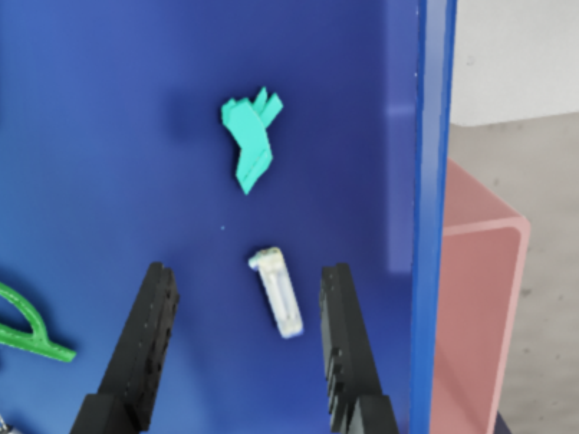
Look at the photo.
What's the camera's distance to the spot at x=2, y=160? Reply in plain English.
=> About 18.3 centimeters from the camera.
What depth does the camera see the spot at x=548, y=209 at? Reply in plain English.
=> I'd estimate 114.0 centimeters.
Depth comparison between the spot at x=260, y=354 and the spot at x=555, y=59: which is farther? Reply in plain English.
=> The spot at x=555, y=59 is the farther one.
Kindly provide the distance between the spot at x=555, y=59 and the spot at x=260, y=354. Reply in plain English.
=> approx 65.2 centimeters
